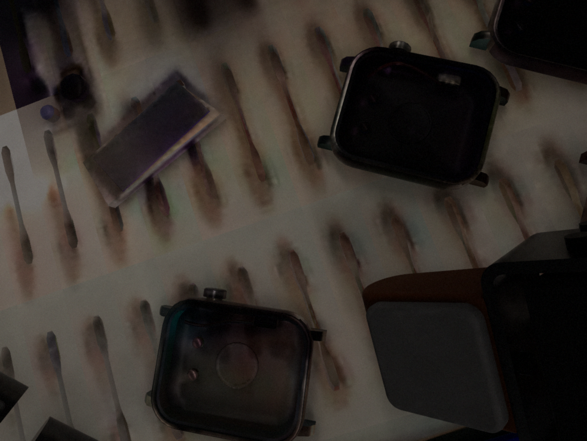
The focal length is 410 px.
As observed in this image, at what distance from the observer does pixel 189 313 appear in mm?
126

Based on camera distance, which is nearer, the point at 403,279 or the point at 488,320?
the point at 488,320

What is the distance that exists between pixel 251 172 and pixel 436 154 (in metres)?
0.058

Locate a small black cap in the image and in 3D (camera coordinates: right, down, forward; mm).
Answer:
(79, 87), at (-73, -45, 140)

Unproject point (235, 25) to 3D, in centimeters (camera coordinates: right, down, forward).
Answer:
(-2.0, -6.6, 14.0)

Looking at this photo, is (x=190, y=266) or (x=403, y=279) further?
(x=190, y=266)

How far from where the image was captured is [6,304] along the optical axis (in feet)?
0.449

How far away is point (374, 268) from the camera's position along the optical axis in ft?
0.404

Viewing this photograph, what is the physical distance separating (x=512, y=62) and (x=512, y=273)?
0.084m

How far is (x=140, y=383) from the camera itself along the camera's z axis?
5.02 inches

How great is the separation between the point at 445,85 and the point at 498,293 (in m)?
0.078

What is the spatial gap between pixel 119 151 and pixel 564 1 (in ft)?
0.480

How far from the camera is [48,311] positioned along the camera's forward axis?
0.135m

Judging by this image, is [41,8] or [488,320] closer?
[488,320]

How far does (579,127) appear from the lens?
0.397 ft

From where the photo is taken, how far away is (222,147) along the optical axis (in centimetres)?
13.4

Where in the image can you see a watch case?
[224,376]

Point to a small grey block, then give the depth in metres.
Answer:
[106, 168], 0.133 metres

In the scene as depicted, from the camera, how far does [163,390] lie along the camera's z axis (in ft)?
0.393

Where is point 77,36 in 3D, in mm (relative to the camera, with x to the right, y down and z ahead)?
(-77, -66, 147)
